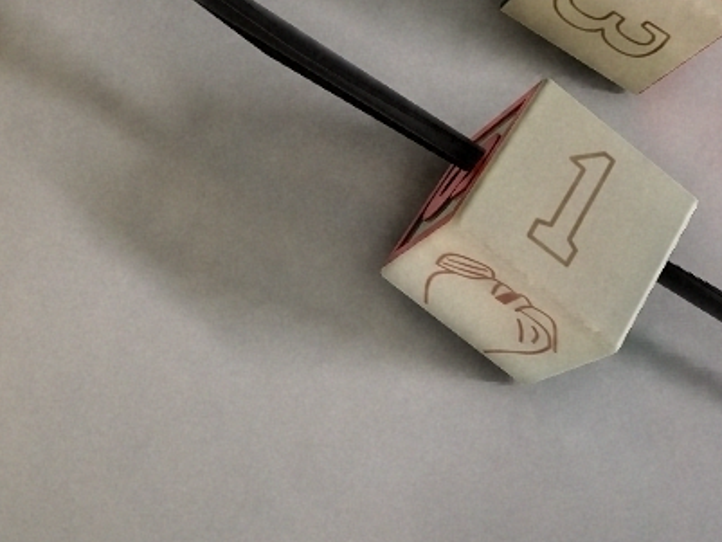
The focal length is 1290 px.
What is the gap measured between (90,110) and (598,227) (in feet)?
0.256

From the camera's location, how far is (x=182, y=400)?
0.190m

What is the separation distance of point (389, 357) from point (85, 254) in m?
0.049

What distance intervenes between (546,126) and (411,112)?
20mm

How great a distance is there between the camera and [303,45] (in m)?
0.181

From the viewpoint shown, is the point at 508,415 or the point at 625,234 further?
the point at 508,415

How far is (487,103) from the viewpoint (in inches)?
8.64

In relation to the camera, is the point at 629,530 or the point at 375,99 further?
the point at 629,530

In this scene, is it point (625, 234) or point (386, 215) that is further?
point (386, 215)

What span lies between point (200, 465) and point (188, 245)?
33 millimetres

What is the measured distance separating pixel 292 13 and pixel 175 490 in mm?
79

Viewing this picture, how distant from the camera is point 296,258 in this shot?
0.201 m

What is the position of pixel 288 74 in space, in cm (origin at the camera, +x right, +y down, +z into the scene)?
(-1.2, -3.2, 20.8)

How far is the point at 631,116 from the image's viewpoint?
0.229m

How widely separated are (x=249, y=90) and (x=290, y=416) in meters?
0.052

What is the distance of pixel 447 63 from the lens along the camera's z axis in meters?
0.219

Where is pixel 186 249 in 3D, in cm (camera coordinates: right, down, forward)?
(-2.6, -0.3, 19.5)

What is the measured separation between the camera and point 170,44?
203 mm

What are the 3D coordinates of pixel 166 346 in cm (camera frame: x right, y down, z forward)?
(-2.8, 1.1, 19.1)

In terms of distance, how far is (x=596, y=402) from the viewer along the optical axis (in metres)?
0.212

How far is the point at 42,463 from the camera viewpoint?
18.1cm
